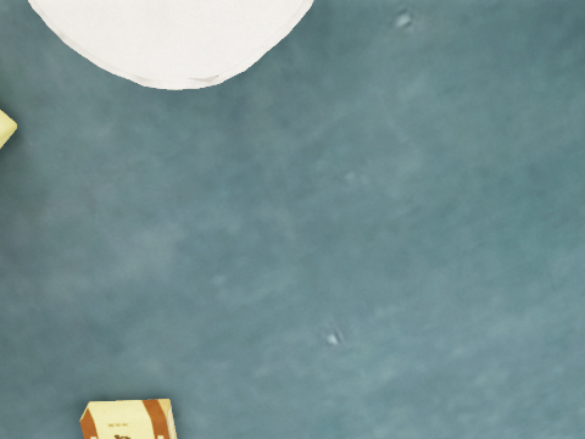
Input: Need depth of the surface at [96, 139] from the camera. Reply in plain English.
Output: Close to 39.9 centimetres.
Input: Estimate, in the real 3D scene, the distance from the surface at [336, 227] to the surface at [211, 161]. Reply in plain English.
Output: Somewhere around 9.1 centimetres.
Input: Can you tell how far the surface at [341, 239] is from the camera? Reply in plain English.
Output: Depth: 41.7 centimetres.
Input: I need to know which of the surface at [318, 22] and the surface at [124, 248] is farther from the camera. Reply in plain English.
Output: The surface at [124, 248] is further away.
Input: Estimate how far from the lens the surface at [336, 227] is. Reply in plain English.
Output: 41.3 centimetres from the camera.
